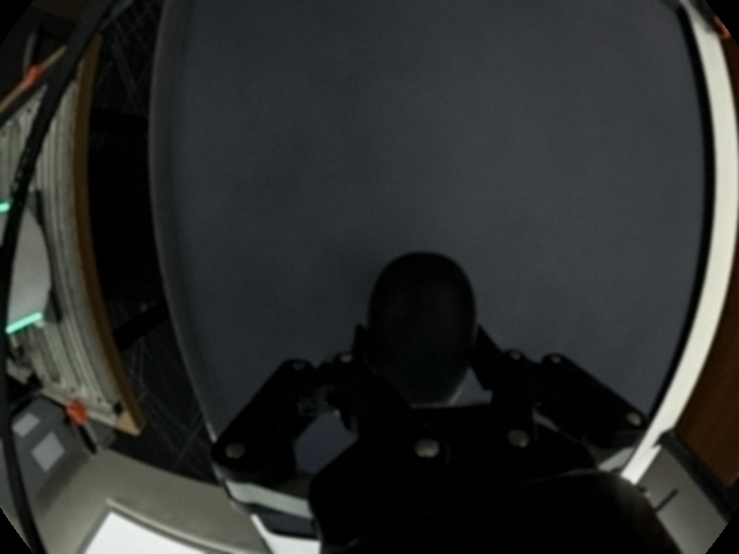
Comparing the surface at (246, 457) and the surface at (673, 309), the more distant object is the surface at (673, 309).
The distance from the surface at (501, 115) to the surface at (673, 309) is 32.4 cm.
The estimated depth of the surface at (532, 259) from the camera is 21.9 cm.
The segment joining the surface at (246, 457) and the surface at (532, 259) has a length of 23.5 cm.
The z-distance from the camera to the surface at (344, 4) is 16.5 cm.
